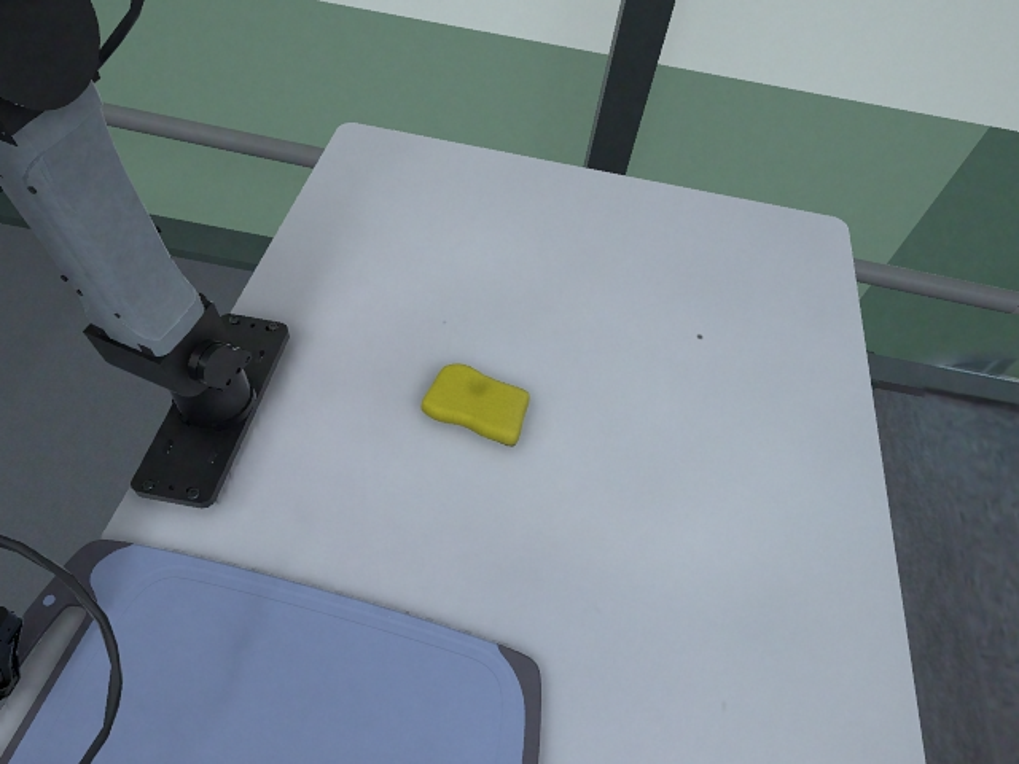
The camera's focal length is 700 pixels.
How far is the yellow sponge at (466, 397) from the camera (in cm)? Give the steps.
True span ≈ 9.3 cm
Edge pixels: (431, 385), (523, 418)
Span in pixels = sqrt((523 - 431)^2 + (418 - 385)^2) = 98 px
Distance from the camera = focal length * true span / span in pixels = 700 * 9.3 / 98 = 66.4 cm
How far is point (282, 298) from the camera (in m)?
0.74
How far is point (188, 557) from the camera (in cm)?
56.1
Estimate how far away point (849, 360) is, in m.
0.76
